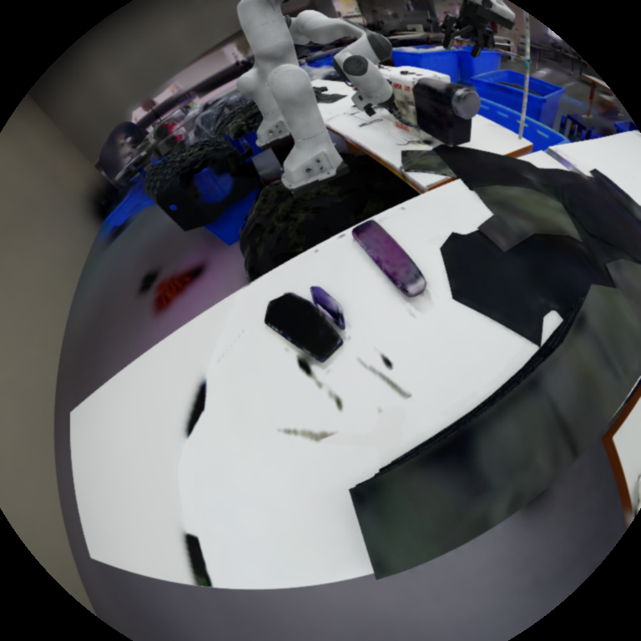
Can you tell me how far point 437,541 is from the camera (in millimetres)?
238

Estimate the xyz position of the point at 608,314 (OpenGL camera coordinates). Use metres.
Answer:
(0.538, 0.012, -0.256)

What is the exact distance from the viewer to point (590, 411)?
8.75 inches

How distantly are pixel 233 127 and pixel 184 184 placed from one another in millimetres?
503

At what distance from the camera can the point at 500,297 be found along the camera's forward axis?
433 millimetres

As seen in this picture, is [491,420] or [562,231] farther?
[562,231]

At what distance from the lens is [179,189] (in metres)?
1.333

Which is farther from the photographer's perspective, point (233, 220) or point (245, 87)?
point (233, 220)

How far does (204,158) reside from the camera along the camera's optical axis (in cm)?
132.8

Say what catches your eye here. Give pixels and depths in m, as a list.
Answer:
- flat black block (292, 308): 0.567 m
- purple elongated bar (388, 259): 0.520 m

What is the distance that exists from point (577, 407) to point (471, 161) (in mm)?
754

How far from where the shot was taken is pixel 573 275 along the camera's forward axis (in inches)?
14.92

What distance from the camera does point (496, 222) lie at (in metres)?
0.494

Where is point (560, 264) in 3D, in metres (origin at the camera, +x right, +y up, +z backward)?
(0.562, 0.132, -0.401)

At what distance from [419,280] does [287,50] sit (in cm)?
69.8

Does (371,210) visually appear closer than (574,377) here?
No

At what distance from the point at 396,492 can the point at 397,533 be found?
68mm

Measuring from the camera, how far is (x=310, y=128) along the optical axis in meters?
0.604
